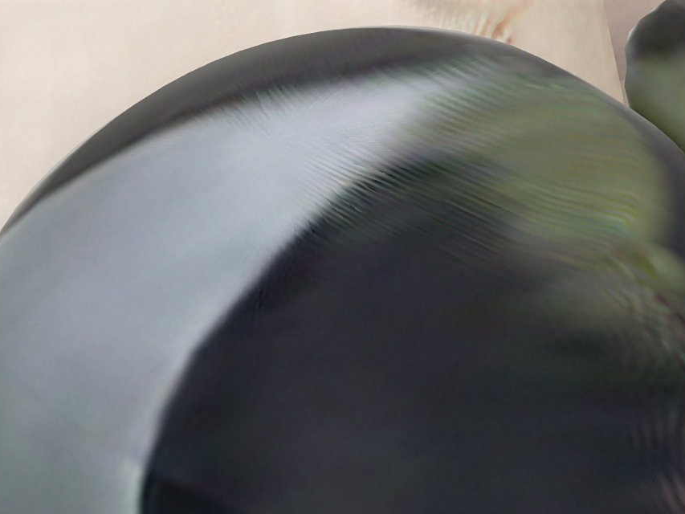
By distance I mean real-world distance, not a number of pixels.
How long would a straight line from point (413,353) to point (222,139) be?
Answer:
About 89 mm
Point (60,11): more than 2000 mm from the lens or not?
Answer:
No
What depth does the camera see point (318,134) at?
Answer:
About 589 mm
